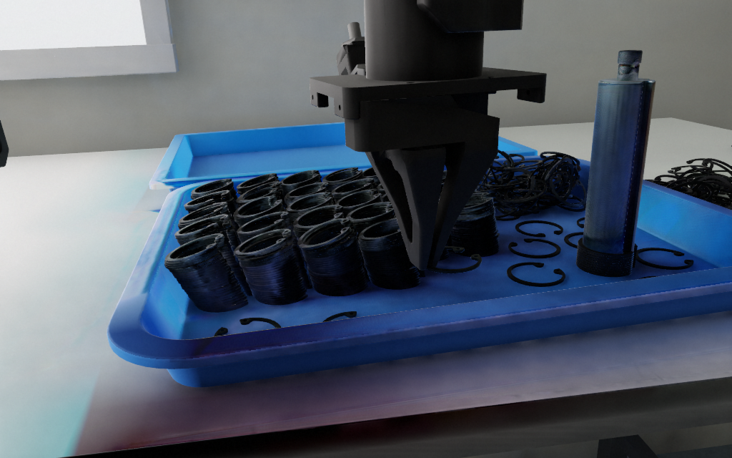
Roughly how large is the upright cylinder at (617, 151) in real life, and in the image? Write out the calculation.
Actual size: about 12.1 cm
Endpoints: (605, 252), (630, 50)
Size in pixels = sqrt((630 - 605)^2 + (252 - 50)^2) = 204 px
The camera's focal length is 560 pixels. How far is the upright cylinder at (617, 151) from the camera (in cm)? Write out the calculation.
Depth = focal length * actual size / size in pixels = 560 * 12.1 / 204 = 33.2 cm
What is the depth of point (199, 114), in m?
0.86
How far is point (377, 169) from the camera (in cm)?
30.3
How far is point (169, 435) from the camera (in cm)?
23.4
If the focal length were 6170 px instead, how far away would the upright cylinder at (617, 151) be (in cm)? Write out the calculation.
Depth = focal length * actual size / size in pixels = 6170 * 12.1 / 204 = 366.0 cm
